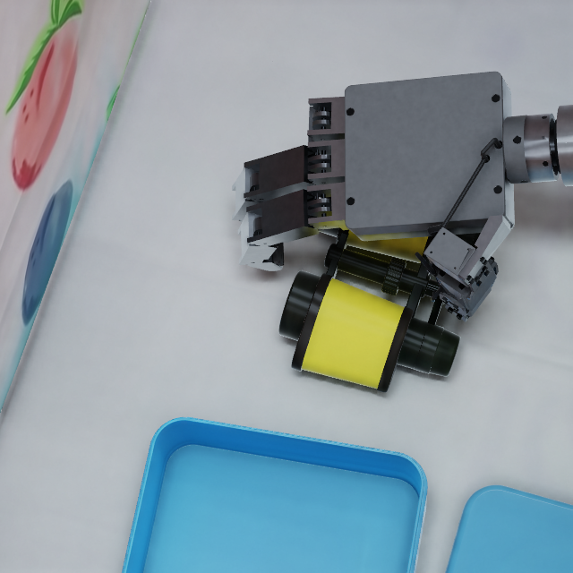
Q: distance between the surface at (437, 310) and the surface at (80, 489) in metres? Roughly is fine.

0.3 metres

Which of the surface at (352, 193) and the surface at (100, 193) is at the front, depth-wise?

the surface at (352, 193)

How far away does the surface at (115, 2) sit from the point where this was shot in metres? Roughly is fine.

1.3 metres

Looking at this photo, what's the depth of the surface at (437, 310) in metres? Roughly is fine.

1.3 metres

